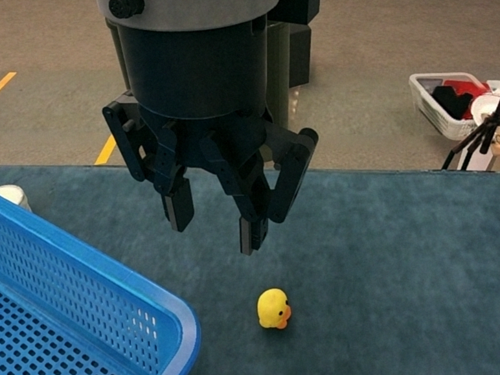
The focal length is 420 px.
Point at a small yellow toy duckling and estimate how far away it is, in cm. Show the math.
Pixel: (275, 307)
Opposite edges: (257, 308), (290, 308)
Size in the image = 290 - 257 = 33 px
Real size ≈ 3.1 cm
Depth = focal length · real size / size in the image = 420 · 3.1 / 33 = 39.5 cm
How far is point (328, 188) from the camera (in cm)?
54.4
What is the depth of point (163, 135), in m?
0.241
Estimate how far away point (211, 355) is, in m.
0.384
